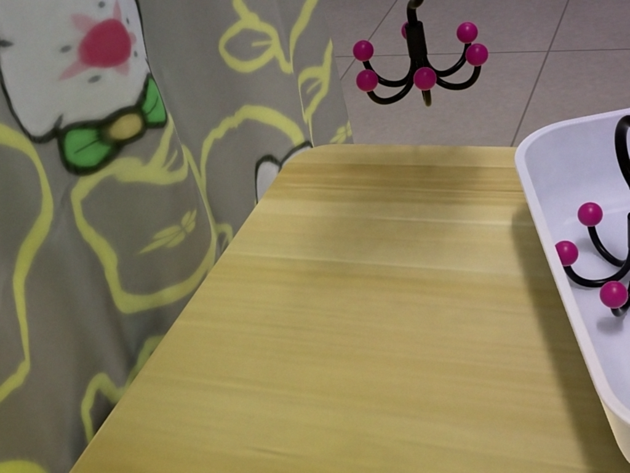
Q1. Is the spot at pixel 445,469 nearer the camera than the black hook near 426,76, or is it the reverse?
A1. The spot at pixel 445,469

Q2. Is the spot at pixel 294,244 nearer the camera than the spot at pixel 288,440, or is it the reverse?
A2. The spot at pixel 288,440

Q3. Is the spot at pixel 617,129 nearer the camera than the spot at pixel 374,164, or is it the reverse?
A3. The spot at pixel 617,129

Q4. Depth to the spot at pixel 155,435, please.
A4. Approximately 686 mm

Q5. What is the distance between the camera and the spot at pixel 602,279?
A5. Approximately 707 mm

Q6. In the actual world, the spot at pixel 155,435 is how far from the black hook near 426,76?
A6. Approximately 362 mm

Q7. What's the 3D distance the spot at pixel 602,279 to the spot at pixel 374,164?
A7. Approximately 296 mm

Q8. Work out how far the spot at pixel 445,469 is from the spot at pixel 294,244.
A8. Approximately 303 mm

